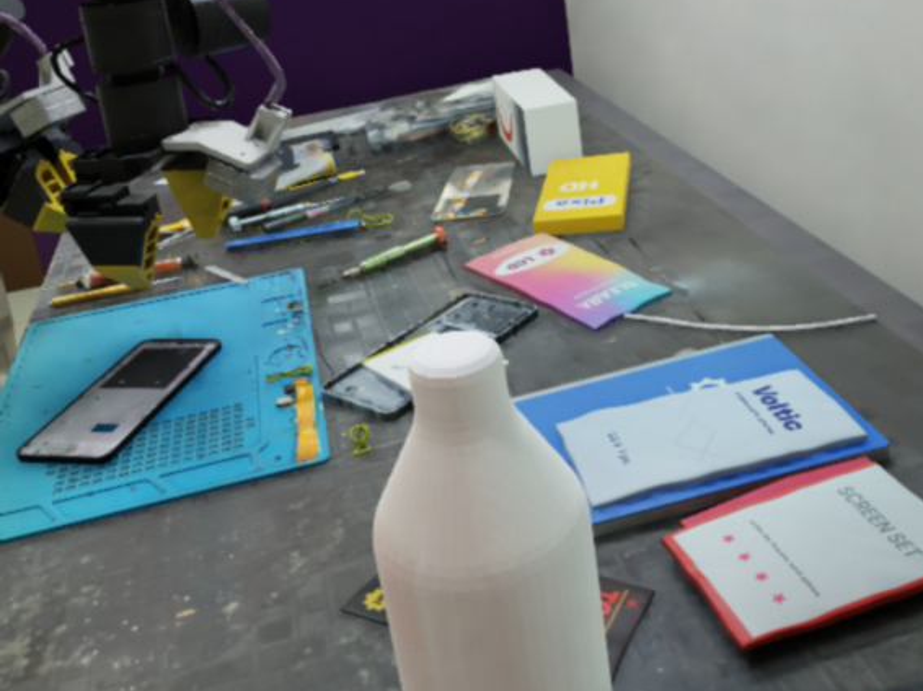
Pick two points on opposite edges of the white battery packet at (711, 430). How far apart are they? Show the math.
True size ≈ 16.5 cm
Endpoints: (574, 466), (833, 399)
Apparent size = sqrt((833 - 574)^2 + (466 - 399)^2) = 268 px
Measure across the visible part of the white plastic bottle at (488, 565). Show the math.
True size ≈ 7.3 cm
Endpoints: (380, 579), (595, 552)
Apparent size = sqrt((595 - 380)^2 + (579 - 552)^2) = 217 px
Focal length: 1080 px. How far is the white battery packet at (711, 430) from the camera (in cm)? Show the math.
Distance = focal length * true size / apparent size = 1080 * 16.5 / 268 = 66.5 cm
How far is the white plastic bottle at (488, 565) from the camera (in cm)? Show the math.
Distance = focal length * true size / apparent size = 1080 * 7.3 / 217 = 36.3 cm
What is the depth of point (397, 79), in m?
1.58
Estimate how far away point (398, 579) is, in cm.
35.7
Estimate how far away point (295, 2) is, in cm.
150.9
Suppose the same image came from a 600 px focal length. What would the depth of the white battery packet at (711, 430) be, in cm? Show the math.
Distance = focal length * true size / apparent size = 600 * 16.5 / 268 = 36.9 cm
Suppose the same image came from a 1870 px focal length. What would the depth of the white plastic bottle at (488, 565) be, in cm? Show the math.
Distance = focal length * true size / apparent size = 1870 * 7.3 / 217 = 62.9 cm
